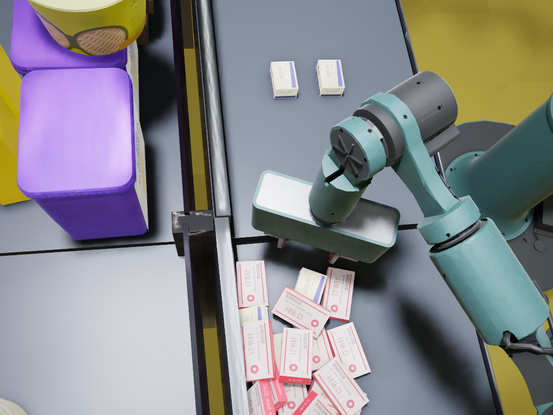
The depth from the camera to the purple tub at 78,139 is 571mm.
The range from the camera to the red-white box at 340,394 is 658mm.
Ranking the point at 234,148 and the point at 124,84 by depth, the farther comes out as the point at 234,148.
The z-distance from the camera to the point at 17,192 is 704mm.
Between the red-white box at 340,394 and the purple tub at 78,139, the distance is 432mm.
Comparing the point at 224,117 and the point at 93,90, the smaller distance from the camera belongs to the point at 93,90.
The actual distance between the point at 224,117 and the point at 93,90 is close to 251mm.
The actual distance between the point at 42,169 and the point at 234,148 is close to 303mm.
